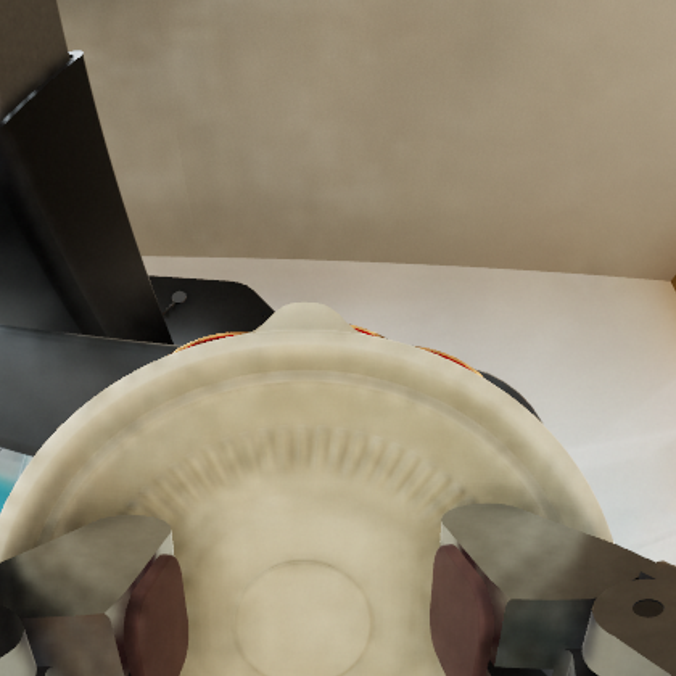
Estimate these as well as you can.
Prompt: Has the point at x=348, y=502 got more than 5 centimeters of space between it and the camera?
Response: Yep

Prompt: What's the additional depth of the point at x=647, y=276 compared with the point at x=461, y=465?
Response: Around 119.4 centimeters

Prompt: Compared with the point at x=102, y=564, is the point at x=123, y=57 closer to the camera?
Response: Nope

Prompt: How far into the scene is the point at x=227, y=511, counting from the camera?
Response: Around 12.0 centimeters

Prompt: What is the distance between the camera and the point at x=173, y=474?
Response: Around 10.9 centimeters

Prompt: Distance from the point at x=461, y=465 to the point at x=227, y=511?
Response: Around 6.9 centimeters

